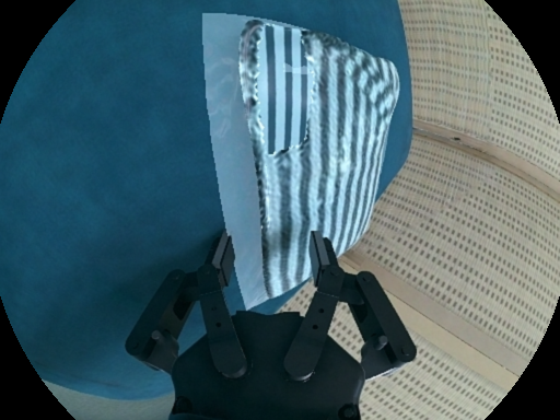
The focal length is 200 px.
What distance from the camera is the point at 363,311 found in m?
0.103

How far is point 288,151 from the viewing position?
131mm

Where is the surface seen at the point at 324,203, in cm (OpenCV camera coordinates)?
(3.9, -0.5, 17.3)

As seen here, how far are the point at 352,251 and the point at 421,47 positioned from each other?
622mm

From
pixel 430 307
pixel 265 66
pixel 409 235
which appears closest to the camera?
pixel 265 66

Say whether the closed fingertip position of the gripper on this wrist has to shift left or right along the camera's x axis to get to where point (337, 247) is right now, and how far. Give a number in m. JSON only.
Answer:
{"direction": "right", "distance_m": 0.073}

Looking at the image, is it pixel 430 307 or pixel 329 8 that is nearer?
pixel 329 8

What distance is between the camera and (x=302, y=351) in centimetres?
6.3

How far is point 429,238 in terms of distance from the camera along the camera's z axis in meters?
0.371

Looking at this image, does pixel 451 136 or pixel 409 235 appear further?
pixel 451 136

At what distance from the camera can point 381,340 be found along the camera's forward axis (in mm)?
69

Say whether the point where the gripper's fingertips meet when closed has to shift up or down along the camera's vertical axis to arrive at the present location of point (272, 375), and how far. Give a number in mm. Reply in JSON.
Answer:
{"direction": "down", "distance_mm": 41}

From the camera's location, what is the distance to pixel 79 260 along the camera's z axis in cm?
8.0

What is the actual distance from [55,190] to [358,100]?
8.65 inches

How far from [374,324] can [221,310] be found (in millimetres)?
74

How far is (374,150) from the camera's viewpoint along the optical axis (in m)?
0.190

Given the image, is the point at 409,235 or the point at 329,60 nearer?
the point at 329,60

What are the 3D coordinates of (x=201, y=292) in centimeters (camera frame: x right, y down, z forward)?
(-4.1, 4.3, 9.4)

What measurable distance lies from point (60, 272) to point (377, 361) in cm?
19.1

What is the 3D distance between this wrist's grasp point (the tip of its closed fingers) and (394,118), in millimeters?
269

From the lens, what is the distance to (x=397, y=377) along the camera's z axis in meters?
0.268

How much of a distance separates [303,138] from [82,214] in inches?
5.89

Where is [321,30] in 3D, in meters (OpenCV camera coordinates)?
(0.034, -0.151, 0.119)

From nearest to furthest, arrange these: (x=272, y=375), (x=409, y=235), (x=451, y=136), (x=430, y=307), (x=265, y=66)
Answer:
1. (x=272, y=375)
2. (x=265, y=66)
3. (x=430, y=307)
4. (x=409, y=235)
5. (x=451, y=136)

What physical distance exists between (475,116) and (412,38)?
289 mm

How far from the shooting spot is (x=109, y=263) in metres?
0.096

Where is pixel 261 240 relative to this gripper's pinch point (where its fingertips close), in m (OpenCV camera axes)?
(-0.008, -0.001, 0.002)
